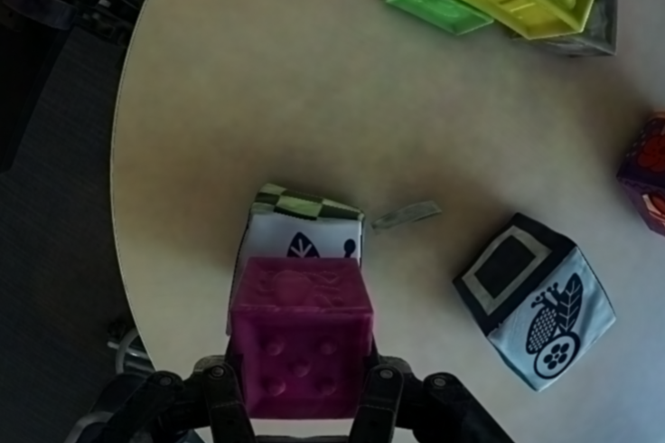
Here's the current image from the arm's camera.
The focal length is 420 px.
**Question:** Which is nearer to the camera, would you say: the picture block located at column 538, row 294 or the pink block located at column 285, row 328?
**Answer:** The pink block.

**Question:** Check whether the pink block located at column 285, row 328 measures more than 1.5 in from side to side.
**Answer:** Yes.

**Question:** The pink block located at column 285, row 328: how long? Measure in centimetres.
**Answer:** 7.5 cm.

